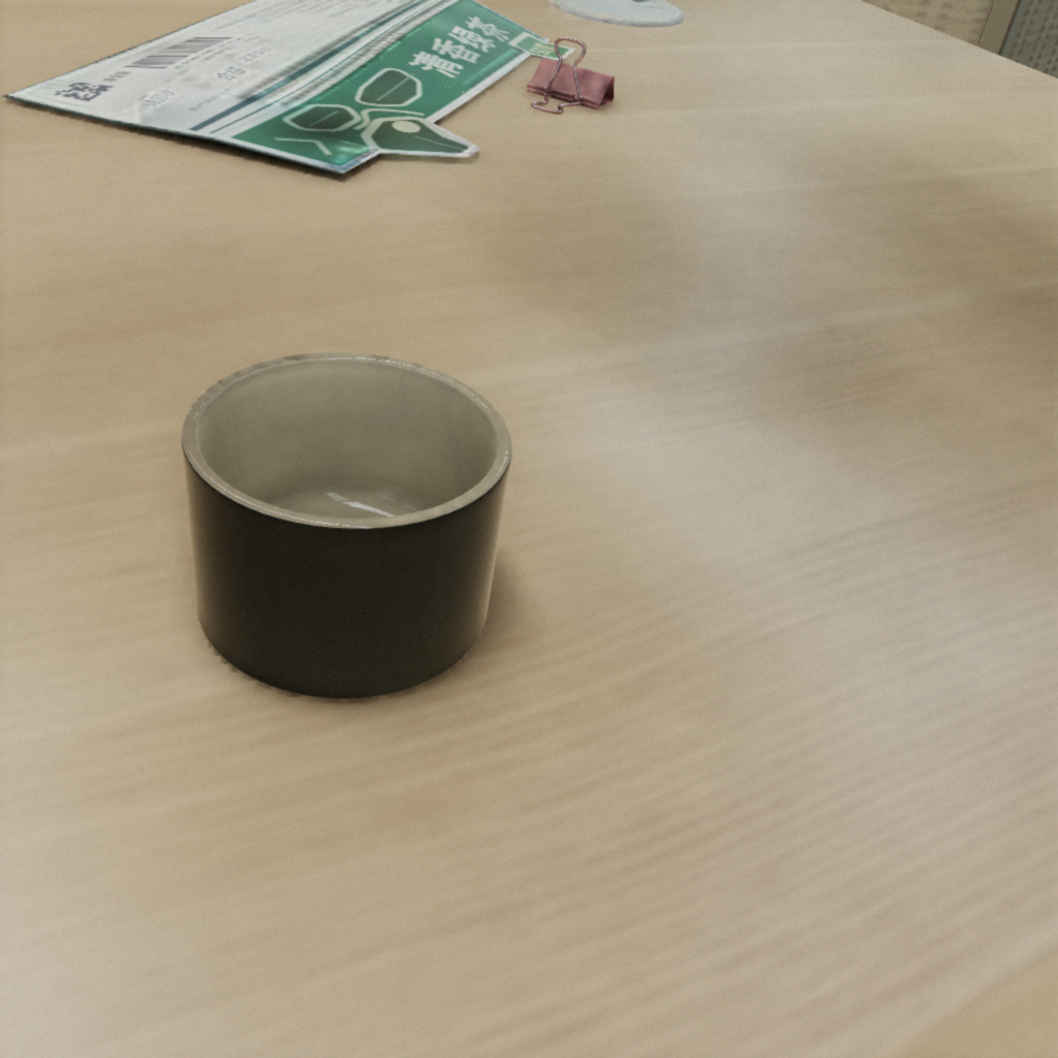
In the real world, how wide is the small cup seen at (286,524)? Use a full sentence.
Edge to edge, the small cup seen at (286,524) spans 0.053 meters.

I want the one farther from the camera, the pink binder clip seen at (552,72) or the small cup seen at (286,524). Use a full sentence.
Of the pink binder clip seen at (552,72) and the small cup seen at (286,524), the one with the larger depth is the pink binder clip.

